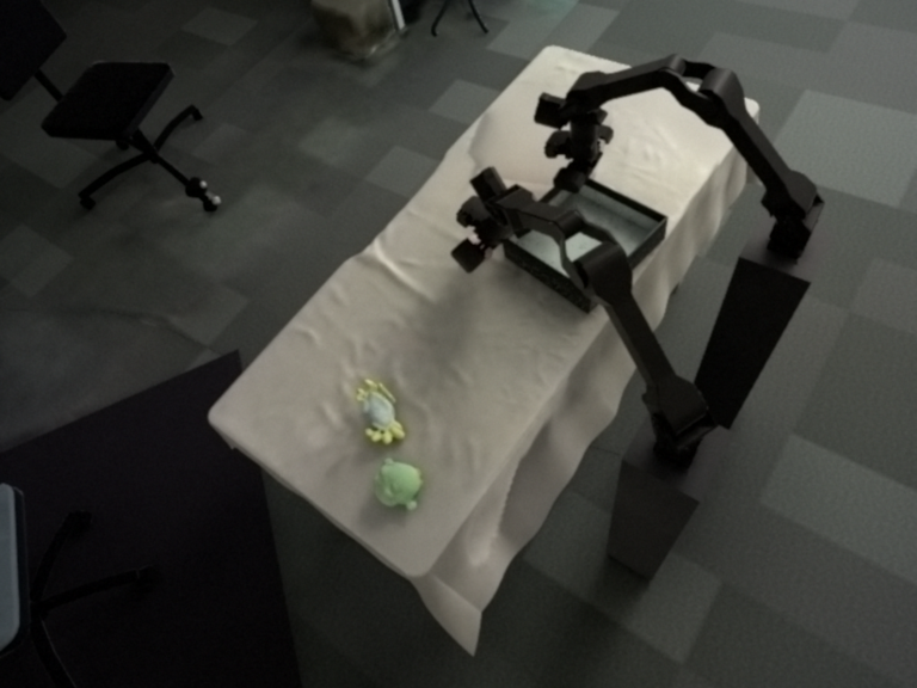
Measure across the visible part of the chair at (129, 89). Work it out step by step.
Physical size ≈ 53.8 cm
Edges: (64, 138), (166, 62)
Size in the image = √((166 - 64)² + (138 - 62)²) = 127 px
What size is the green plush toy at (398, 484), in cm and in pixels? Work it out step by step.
Physical size ≈ 8.6 cm
Edges: (374, 478), (419, 490)
Size in the image = √((419 - 374)² + (490 - 478)²) = 47 px
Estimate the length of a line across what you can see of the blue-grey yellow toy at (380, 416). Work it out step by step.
Physical size ≈ 13.5 cm
Edges: (369, 379), (388, 443)
Size in the image = √((388 - 369)² + (443 - 379)²) = 67 px
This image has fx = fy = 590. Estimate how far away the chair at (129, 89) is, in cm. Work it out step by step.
Distance from the camera = focal length · physical size / size in the image = 590 · 53.8 / 127 = 249.9 cm
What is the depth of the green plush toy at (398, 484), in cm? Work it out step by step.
Distance from the camera = focal length · physical size / size in the image = 590 · 8.6 / 47 = 108.0 cm
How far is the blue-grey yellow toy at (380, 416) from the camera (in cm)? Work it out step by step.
Distance from the camera = focal length · physical size / size in the image = 590 · 13.5 / 67 = 118.9 cm
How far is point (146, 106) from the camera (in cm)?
248.4
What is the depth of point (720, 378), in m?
1.584
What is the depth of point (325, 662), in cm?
168.4
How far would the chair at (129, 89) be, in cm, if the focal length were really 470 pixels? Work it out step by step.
Distance from the camera = focal length · physical size / size in the image = 470 · 53.8 / 127 = 199.1 cm
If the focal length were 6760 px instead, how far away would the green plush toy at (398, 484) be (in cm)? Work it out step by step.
Distance from the camera = focal length · physical size / size in the image = 6760 · 8.6 / 47 = 1236.9 cm
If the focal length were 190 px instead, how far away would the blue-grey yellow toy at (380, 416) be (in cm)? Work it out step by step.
Distance from the camera = focal length · physical size / size in the image = 190 · 13.5 / 67 = 38.3 cm
